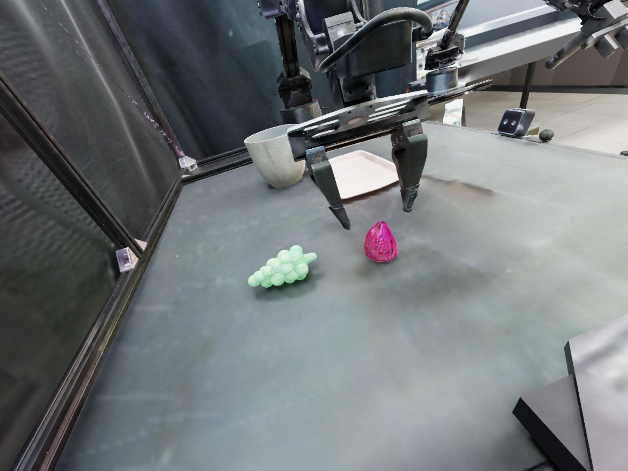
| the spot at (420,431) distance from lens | 0.165 meters |
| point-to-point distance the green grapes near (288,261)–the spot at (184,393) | 0.157 meters |
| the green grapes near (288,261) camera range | 0.290 meters |
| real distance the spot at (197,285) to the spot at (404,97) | 0.341 meters |
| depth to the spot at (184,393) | 0.225 meters |
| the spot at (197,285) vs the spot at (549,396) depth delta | 0.215 meters |
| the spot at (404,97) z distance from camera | 0.251 meters |
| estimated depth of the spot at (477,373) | 0.185 meters |
